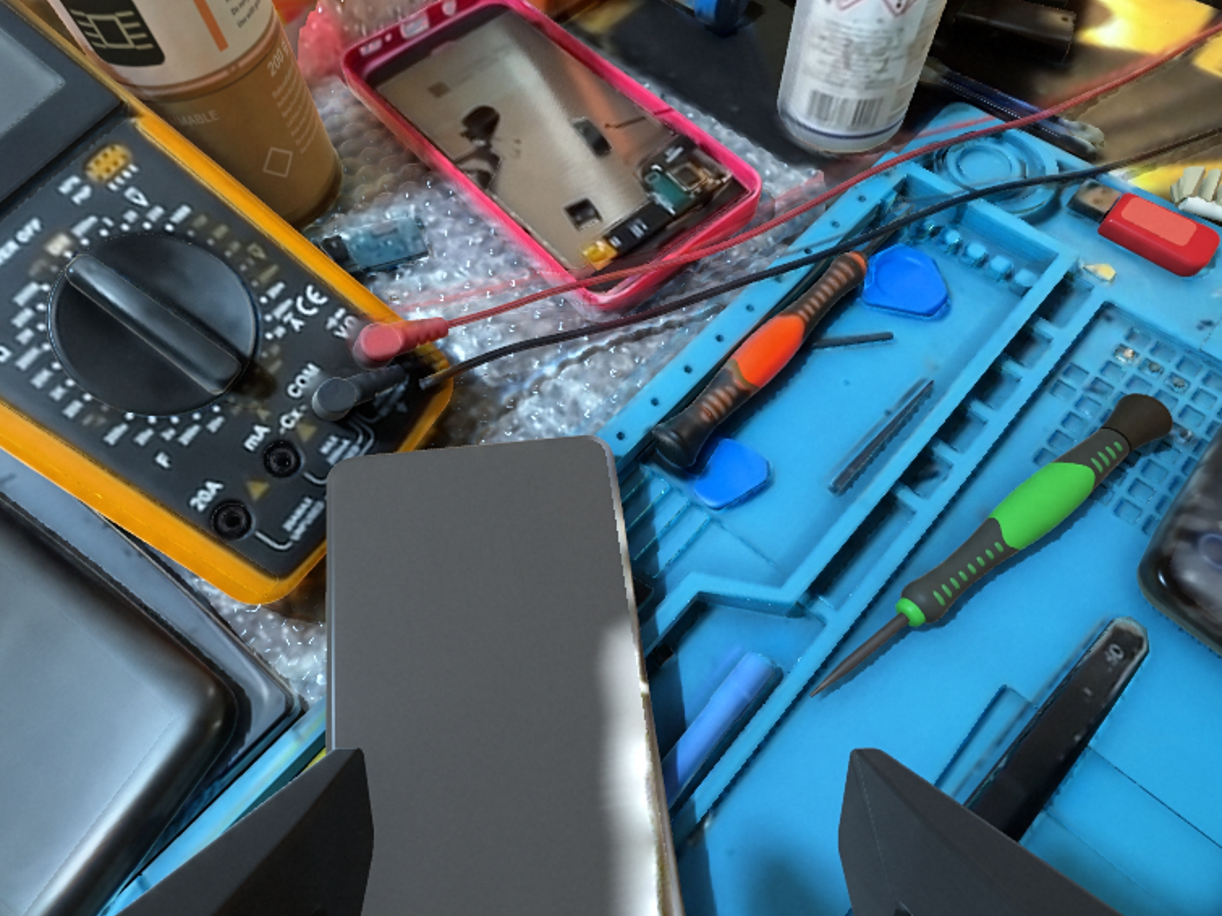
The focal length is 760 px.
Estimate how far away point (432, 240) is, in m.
0.27
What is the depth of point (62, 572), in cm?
20.1
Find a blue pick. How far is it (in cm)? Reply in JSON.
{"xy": [740, 473], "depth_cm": 22.0}
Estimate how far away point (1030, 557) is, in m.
0.21
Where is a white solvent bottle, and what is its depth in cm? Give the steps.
Position in the image: (844, 76)
Edges: (791, 25), (928, 50)
Apparent span = sqrt((928 - 791)^2 + (50 - 25)^2) = 139 px
Real span: about 4.6 cm
Distance from the camera = focal length * real span / apparent span = 760 * 4.6 / 139 = 25.2 cm
